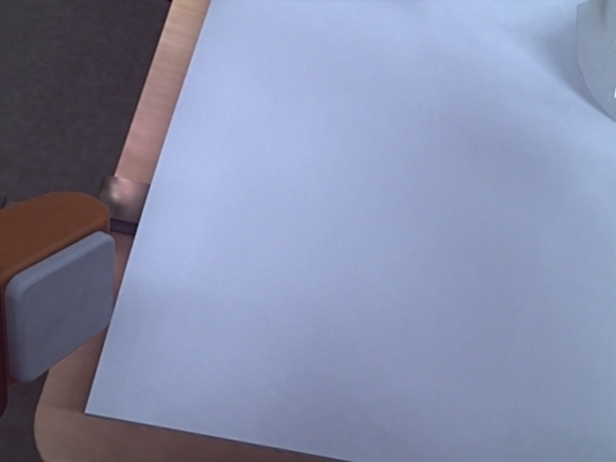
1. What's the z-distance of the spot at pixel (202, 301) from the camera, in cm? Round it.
around 22 cm
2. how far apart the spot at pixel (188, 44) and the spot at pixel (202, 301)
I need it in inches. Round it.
around 6 in
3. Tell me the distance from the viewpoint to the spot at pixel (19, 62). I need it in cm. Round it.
around 103 cm
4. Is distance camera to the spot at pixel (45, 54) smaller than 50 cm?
no
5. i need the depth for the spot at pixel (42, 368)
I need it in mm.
around 115 mm
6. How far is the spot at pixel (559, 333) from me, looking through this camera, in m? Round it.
around 0.26 m
